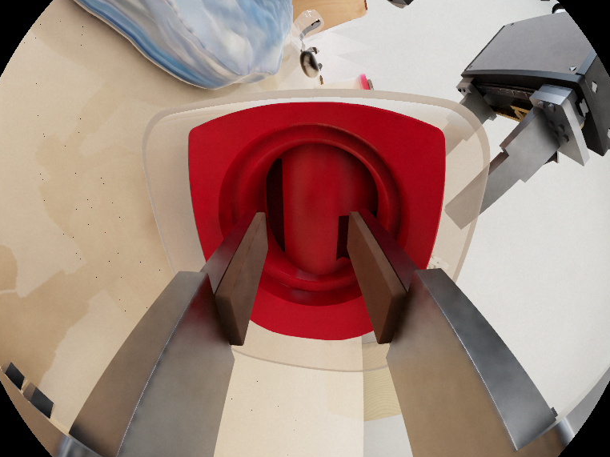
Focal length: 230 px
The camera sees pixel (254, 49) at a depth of 11.5 centimeters.
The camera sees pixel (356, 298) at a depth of 9.9 centimeters.
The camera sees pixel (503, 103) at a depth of 11.8 centimeters.
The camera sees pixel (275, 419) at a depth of 14.4 centimeters.
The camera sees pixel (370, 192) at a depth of 10.4 centimeters.
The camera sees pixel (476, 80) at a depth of 12.7 centimeters.
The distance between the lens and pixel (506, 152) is 8.2 centimeters.
